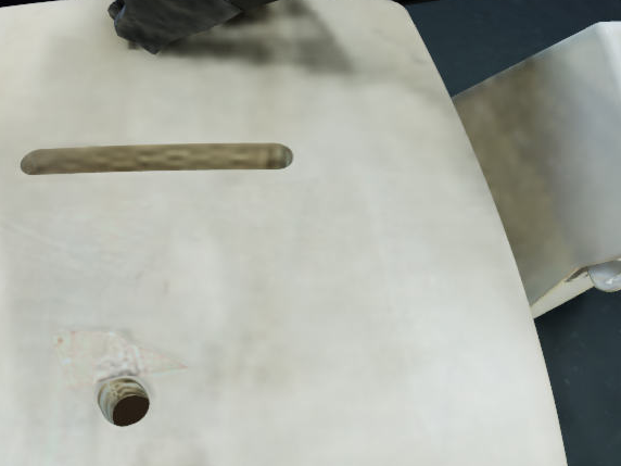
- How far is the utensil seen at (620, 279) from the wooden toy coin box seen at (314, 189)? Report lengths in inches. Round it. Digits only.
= 4
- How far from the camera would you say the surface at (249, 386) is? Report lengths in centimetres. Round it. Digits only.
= 8
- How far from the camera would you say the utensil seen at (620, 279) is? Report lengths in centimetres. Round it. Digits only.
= 15
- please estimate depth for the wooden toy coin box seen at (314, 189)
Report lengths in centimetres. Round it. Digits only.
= 11
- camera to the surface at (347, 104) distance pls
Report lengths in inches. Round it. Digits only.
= 5
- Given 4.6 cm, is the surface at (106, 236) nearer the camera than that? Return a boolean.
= false
